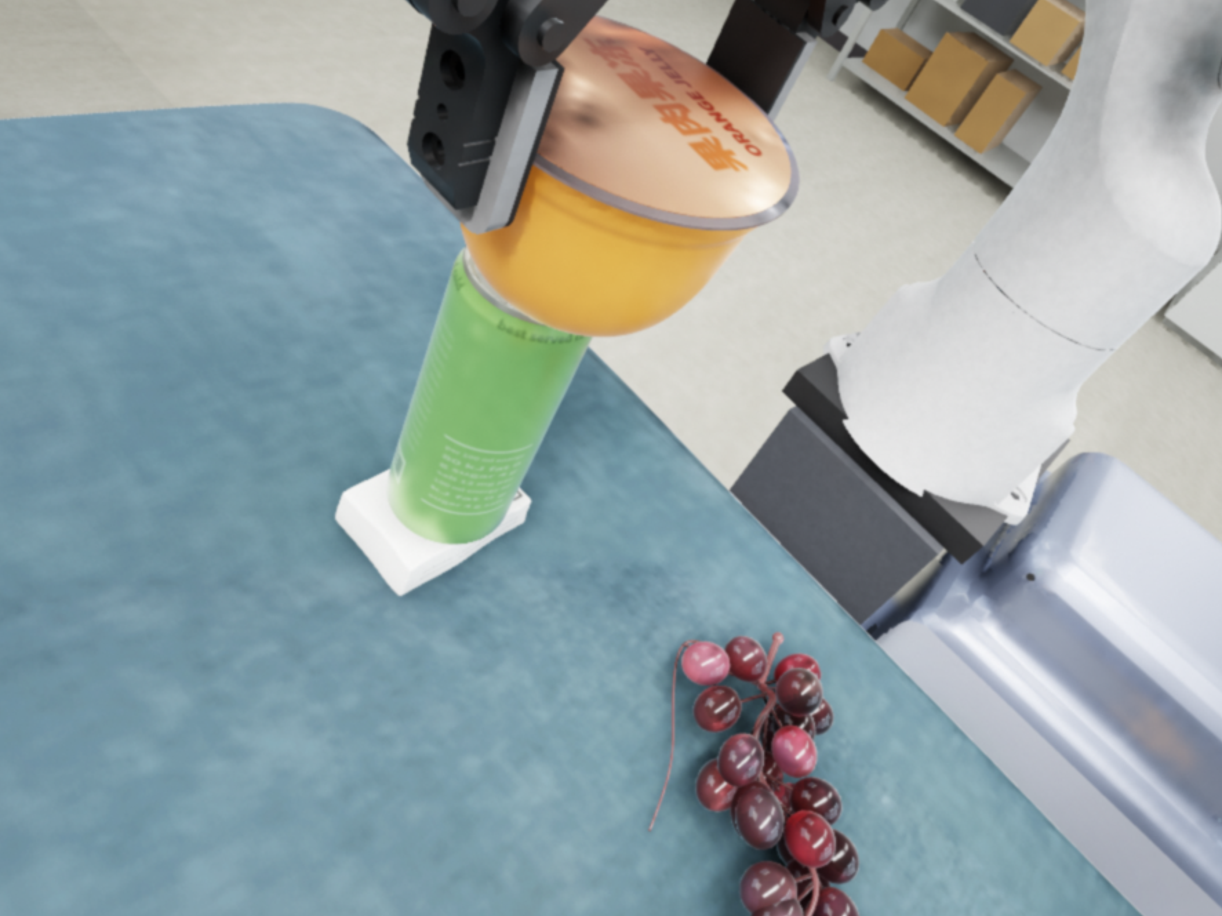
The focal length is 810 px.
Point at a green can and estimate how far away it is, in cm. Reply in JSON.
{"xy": [486, 402], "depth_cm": 30.3}
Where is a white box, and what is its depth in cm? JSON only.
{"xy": [371, 531], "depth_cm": 36.2}
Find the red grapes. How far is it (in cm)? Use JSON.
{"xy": [719, 781], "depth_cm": 33.4}
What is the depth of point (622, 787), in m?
0.347
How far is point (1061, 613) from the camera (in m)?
0.541
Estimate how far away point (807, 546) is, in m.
0.611
